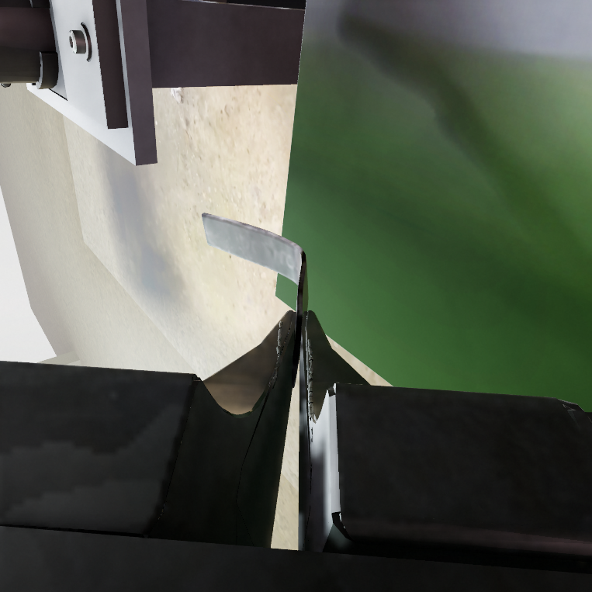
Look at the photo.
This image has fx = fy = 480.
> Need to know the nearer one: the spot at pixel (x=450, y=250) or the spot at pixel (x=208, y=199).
The spot at pixel (x=450, y=250)
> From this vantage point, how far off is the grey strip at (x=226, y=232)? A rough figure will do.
Approx. 8 inches
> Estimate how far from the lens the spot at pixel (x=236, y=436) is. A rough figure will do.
Approx. 2 inches
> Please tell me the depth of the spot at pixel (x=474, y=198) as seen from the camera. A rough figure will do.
Approx. 7 inches
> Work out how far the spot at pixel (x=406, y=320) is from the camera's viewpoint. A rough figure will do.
Approx. 9 inches
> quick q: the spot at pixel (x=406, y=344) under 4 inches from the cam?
No
